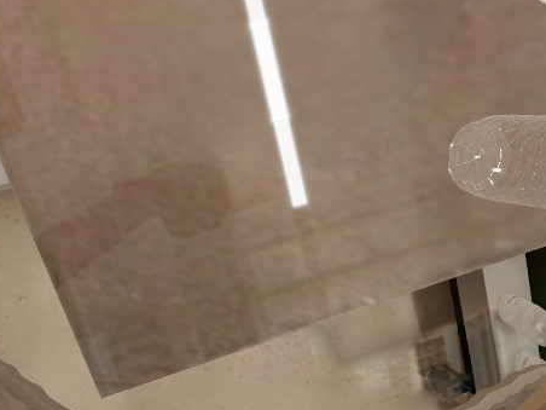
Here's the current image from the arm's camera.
Q: Which has the lower depth value, the point at (251, 206) or the small bottle at (530, 313)? Answer in JSON.
A: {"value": "point at (251, 206)"}
Q: Please give distance of the point at (332, 85) from the small bottle at (530, 313). Give it in cm. Answer in JSON.
A: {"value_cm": 75.8}
Q: what's the real distance the point at (178, 177) to the point at (167, 409)
Give it in cm. Answer in JSON.
A: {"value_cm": 111.5}
